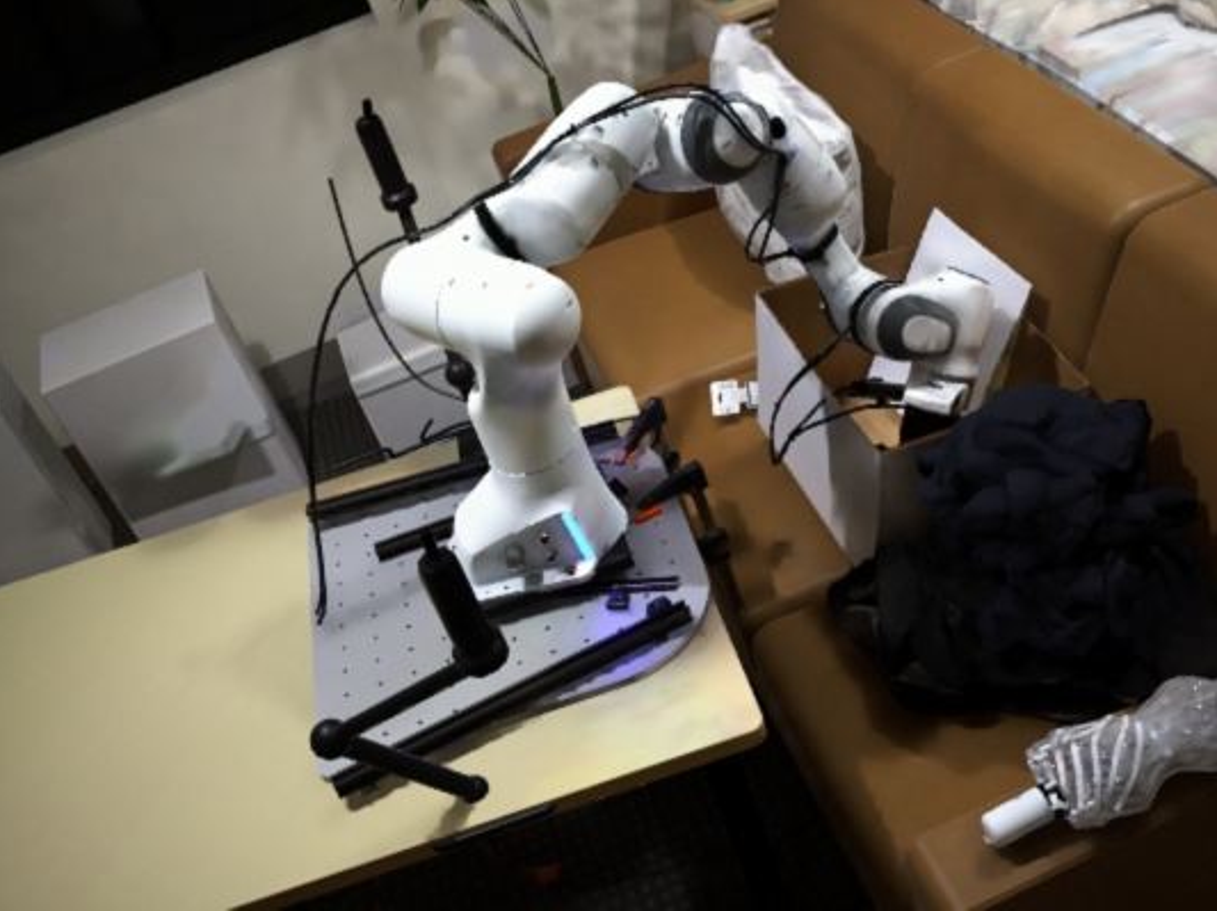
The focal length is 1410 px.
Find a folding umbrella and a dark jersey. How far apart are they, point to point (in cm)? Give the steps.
Folding umbrella: at (1197, 740), depth ≈ 130.8 cm
Dark jersey: at (1067, 519), depth ≈ 158.7 cm
Offset in the image plane ≈ 19.7 cm
Depth offset = 158.7 − 130.8 = 27.9 cm
Distance = √(offset in the image plane² + depth offset²) = √(19.7² + 27.9²) = 34.2 cm
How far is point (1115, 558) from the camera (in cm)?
160.0
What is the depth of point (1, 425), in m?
2.90
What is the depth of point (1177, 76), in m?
2.39
